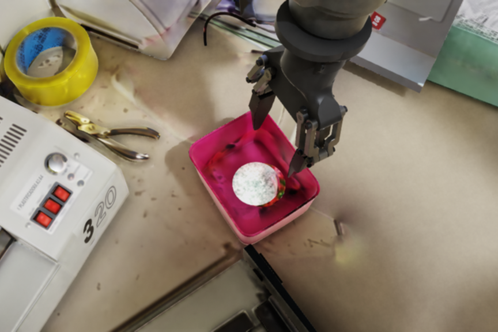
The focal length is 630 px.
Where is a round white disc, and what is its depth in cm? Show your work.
Location: (249, 181)
Endpoints: (232, 183), (279, 183)
Size in the image = 279 − 232 = 47 px
Actual size ≈ 5.3 cm
Distance from the camera = focal length × actual size ÷ size in the image = 630 × 5.3 ÷ 47 = 71.0 cm
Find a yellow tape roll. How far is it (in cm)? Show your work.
Location: (21, 49)
Endpoints: (17, 87), (88, 34)
Size in the image = √((88 − 17)² + (87 − 34)²) = 89 px
Actual size ≈ 10.8 cm
Distance from the camera = focal length × actual size ÷ size in the image = 630 × 10.8 ÷ 89 = 76.4 cm
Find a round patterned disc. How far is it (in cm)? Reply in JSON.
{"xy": [282, 191], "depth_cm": 70.5}
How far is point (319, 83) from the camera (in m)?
0.524
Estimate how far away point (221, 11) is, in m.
0.806
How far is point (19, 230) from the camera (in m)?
0.626
